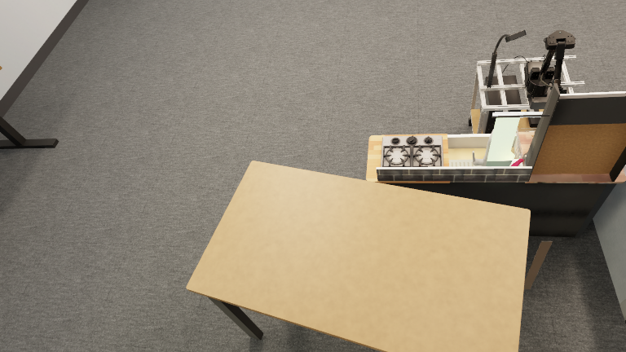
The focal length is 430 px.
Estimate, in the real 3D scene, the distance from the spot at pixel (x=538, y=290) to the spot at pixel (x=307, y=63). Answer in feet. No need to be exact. Roughly 8 feet.
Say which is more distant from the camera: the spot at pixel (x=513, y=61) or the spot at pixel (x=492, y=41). The spot at pixel (x=492, y=41).
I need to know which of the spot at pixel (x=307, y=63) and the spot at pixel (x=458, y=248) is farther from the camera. The spot at pixel (x=307, y=63).
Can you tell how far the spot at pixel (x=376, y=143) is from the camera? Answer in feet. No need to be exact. Roughly 7 feet.
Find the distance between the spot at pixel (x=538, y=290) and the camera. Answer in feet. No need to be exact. Roughly 7 feet.
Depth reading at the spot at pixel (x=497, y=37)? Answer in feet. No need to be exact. Roughly 11 feet.
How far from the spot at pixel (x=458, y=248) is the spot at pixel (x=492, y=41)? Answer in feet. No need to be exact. Roughly 7 feet.
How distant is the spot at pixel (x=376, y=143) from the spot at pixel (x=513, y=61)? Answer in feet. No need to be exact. Roughly 3 feet.
